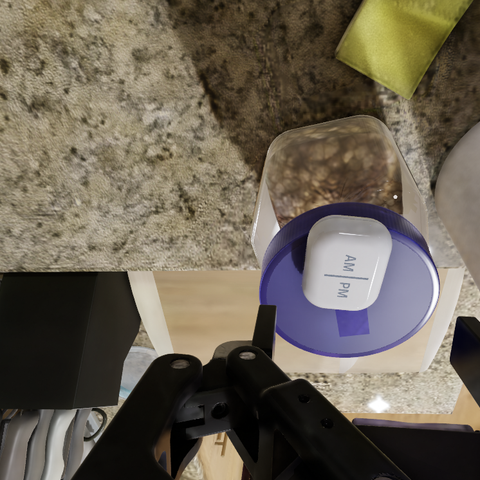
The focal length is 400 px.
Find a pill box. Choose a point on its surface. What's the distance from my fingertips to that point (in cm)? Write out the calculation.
Where the fingertips would meet: at (361, 322), depth ≈ 17.2 cm
Pill box: at (346, 268), depth ≈ 21.1 cm
Forward = object depth - fingertip depth = 21.1 - 17.2 = 3.9 cm
Right of the fingertips ≈ -0.1 cm
Down from the fingertips ≈ -2.1 cm
Straight-line distance = √(forward² + right² + down²) = √(3.9² + (-0.1)² + (-2.1)²) = 4.4 cm
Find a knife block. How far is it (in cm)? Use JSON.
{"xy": [80, 317], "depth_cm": 49.7}
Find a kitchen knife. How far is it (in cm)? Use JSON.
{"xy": [22, 428], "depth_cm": 46.3}
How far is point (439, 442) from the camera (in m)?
0.091
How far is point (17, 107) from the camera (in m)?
0.361
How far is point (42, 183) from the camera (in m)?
0.405
